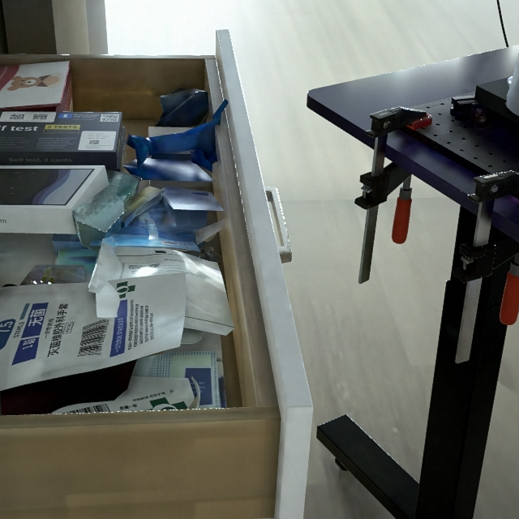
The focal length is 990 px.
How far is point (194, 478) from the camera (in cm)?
75.0
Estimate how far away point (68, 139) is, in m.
1.131
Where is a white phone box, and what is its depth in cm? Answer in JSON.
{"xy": [45, 212], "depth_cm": 98.9}
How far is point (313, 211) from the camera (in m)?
2.626
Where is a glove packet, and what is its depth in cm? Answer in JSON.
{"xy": [109, 269], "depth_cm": 92.1}
